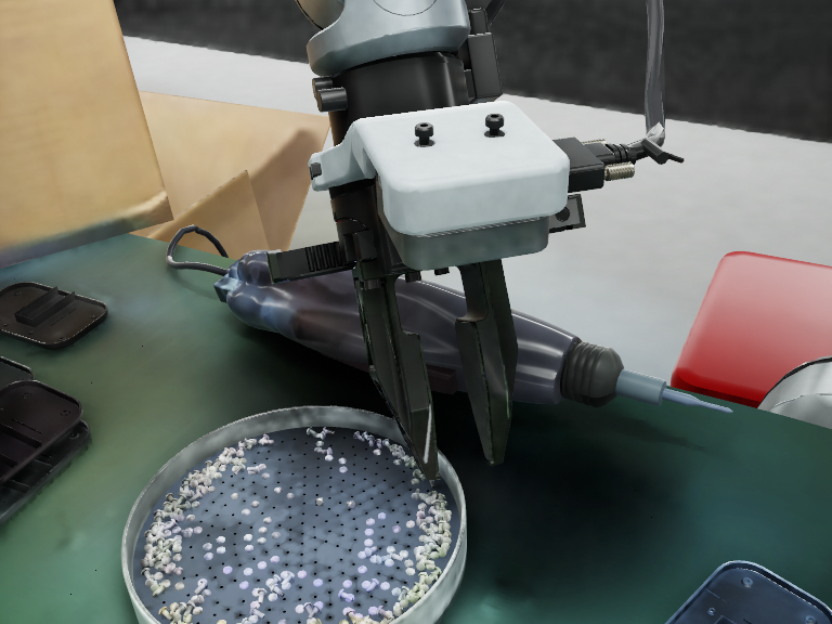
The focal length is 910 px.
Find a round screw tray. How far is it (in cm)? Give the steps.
Location: (316, 548)
Edges: (129, 514), (465, 514)
Apparent span = 465 - 129 = 336 px
Real span ≈ 12.1 cm
Depth = focal length · real span / apparent span = 910 · 12.1 / 336 = 32.8 cm
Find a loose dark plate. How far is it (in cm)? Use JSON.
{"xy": [60, 309], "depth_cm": 46.7}
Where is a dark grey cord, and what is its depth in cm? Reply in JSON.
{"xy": [204, 267], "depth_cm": 46.1}
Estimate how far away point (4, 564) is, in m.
0.329
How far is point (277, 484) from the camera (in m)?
0.344
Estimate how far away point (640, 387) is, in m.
0.352
